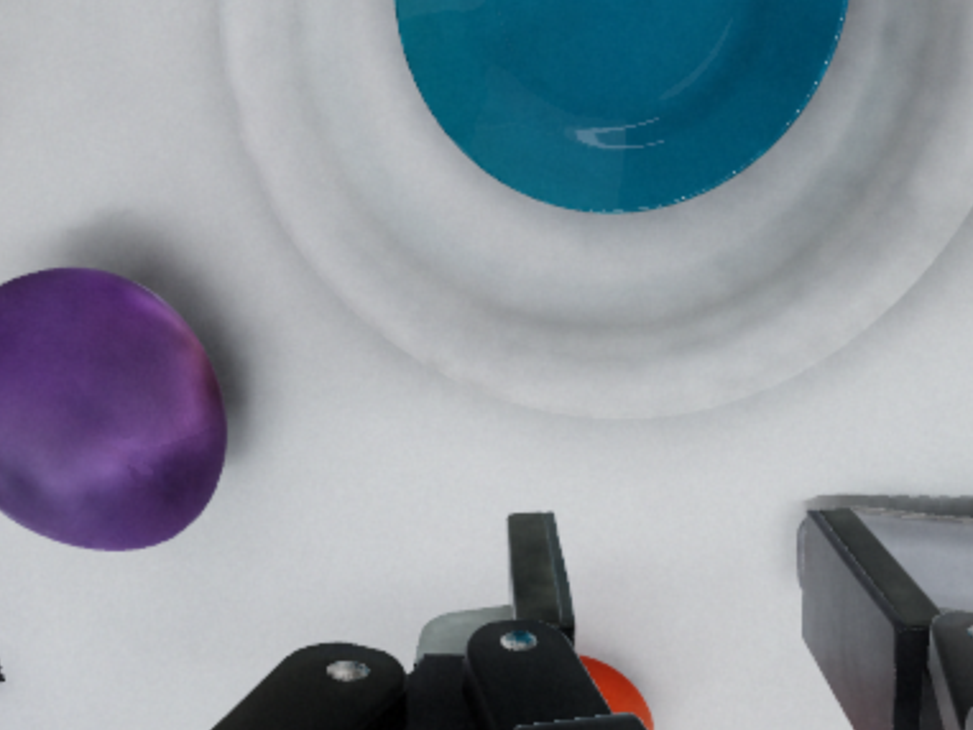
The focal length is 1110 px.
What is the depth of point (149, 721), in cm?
34.9
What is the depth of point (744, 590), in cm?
26.5
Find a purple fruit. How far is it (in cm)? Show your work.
Pixel: (128, 445)
Edges: (81, 268), (81, 548)
Size in pixels = 548 - 268 = 280 px
Real size: about 7.0 cm
Distance = focal length * real size / size in pixels = 1110 * 7.0 / 280 = 27.8 cm
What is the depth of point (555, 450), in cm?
27.6
